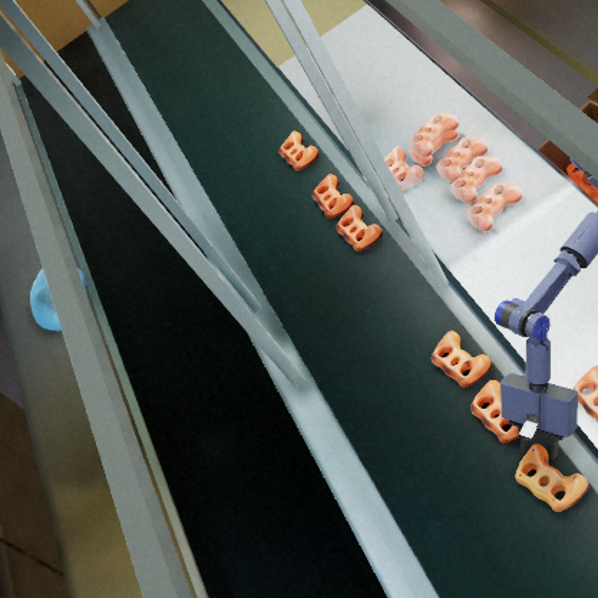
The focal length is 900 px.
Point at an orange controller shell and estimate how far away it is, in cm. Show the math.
Pixel: (577, 483)
Edge pixels: (523, 458), (578, 500)
Apparent size = sqrt((578 - 523)**2 + (500 - 458)**2) = 69 px
Physical size ~ 13.9 cm
Distance from the camera = focal length * physical size / apparent size = 900 * 13.9 / 69 = 181.3 cm
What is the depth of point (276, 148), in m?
2.821
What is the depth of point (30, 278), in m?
2.992
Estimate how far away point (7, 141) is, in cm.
107.2
